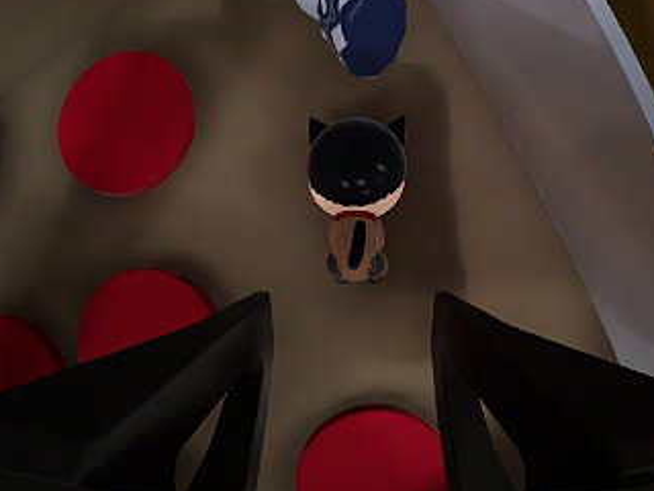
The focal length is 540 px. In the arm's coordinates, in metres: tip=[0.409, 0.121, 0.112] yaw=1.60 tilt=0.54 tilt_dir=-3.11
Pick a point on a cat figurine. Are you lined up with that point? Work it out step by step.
Cat figurine: at (350, 183)
Spot straight below the gripper: (353, 310)
Error right in the image ≈ -0.001 m
Error up in the image ≈ 0.032 m
Image right, in the arm's axes = (cos(yaw), sin(yaw)) = (cos(1.60), sin(1.60)) = (-0.029, 1.000)
Image up, in the arm's axes = (-sin(yaw), cos(yaw)) = (-1.000, -0.029)
Move = error right · image right + error up · image up = -0.001 · (-0.029, 1.000) + 0.032 · (-1.000, -0.029) = (-0.032, -0.002) m
New position = tip + move = (0.409, 0.121) + (-0.032, -0.002) = (0.377, 0.119) m
Distance to move = √((-0.032)² + (-0.002)²) = 0.032 m
Lined up (within 0.02 m)? 0.032 ≥ 0.02, so no
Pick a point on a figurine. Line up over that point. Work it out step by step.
Figurine: at (344, 9)
Spot straight below the gripper: (353, 310)
Error right in the image ≈ -0.003 m
Error up in the image ≈ 0.076 m
Image right, in the arm's axes = (cos(yaw), sin(yaw)) = (cos(1.60), sin(1.60)) = (-0.029, 1.000)
Image up, in the arm's axes = (-sin(yaw), cos(yaw)) = (-1.000, -0.029)
Move = error right · image right + error up · image up = -0.003 · (-0.029, 1.000) + 0.076 · (-1.000, -0.029) = (-0.076, -0.005) m
New position = tip + move = (0.409, 0.121) + (-0.076, -0.005) = (0.333, 0.116) m
Distance to move = √((-0.076)² + (-0.005)²) = 0.076 m
Already lined up (within 0.02 m)? 0.076 ≥ 0.02, so no
